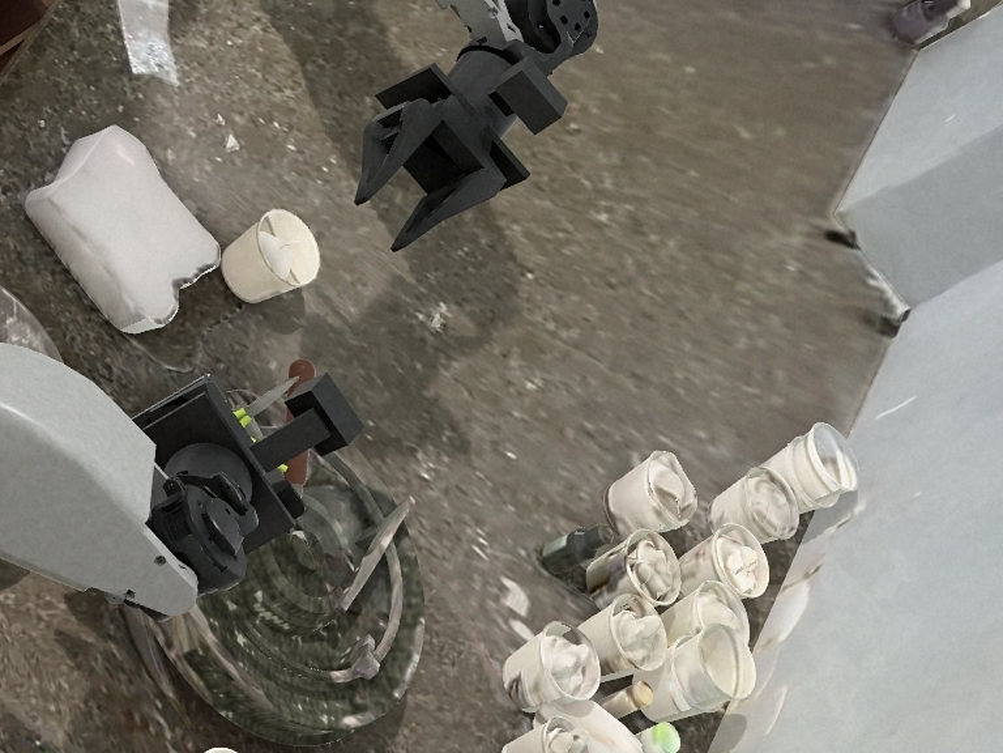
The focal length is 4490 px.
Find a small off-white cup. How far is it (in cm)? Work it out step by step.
Location: (252, 271)
Edge pixels: (236, 296), (308, 228)
Apparent size = sqrt((308 - 236)**2 + (296 - 228)**2) = 99 px
Physical size ~ 7.0 cm
Depth = focal length * physical size / apparent size = 4490 * 7.0 / 99 = 317.5 cm
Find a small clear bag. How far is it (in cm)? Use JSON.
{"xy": [144, 43], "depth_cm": 321.1}
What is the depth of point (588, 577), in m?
3.33
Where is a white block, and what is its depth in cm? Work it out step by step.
Location: (139, 277)
Edge pixels: (66, 155), (177, 302)
Apparent size = sqrt((177 - 66)**2 + (302 - 155)**2) = 184 px
Physical size ~ 12.8 cm
Depth = focal length * physical size / apparent size = 4490 * 12.8 / 184 = 312.3 cm
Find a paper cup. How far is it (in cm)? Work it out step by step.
Location: (758, 501)
Edge pixels: (731, 486), (775, 539)
Apparent size = sqrt((775 - 731)**2 + (539 - 486)**2) = 69 px
Physical size ~ 5.3 cm
Depth = focal length * physical size / apparent size = 4490 * 5.3 / 69 = 344.9 cm
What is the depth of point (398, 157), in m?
2.99
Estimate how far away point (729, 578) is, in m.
3.37
